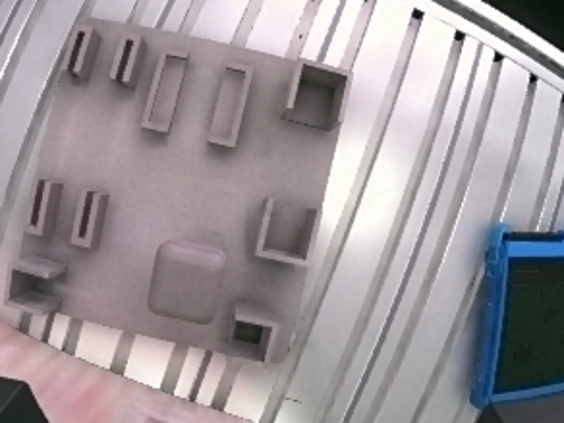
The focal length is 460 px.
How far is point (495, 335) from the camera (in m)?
0.33
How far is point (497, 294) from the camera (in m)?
0.32
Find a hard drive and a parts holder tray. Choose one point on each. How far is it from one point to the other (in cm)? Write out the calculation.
Hard drive: pixel (539, 267), depth ≈ 32.6 cm
Parts holder tray: pixel (170, 230), depth ≈ 31.3 cm
Difference in the image plane ≈ 28.4 cm
Depth difference = 32.6 - 31.3 = 1.3 cm
Total distance = √(difference in the image plane² + depth difference²) = √(28.4² + 1.3²) = 28.4 cm
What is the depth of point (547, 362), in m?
0.33
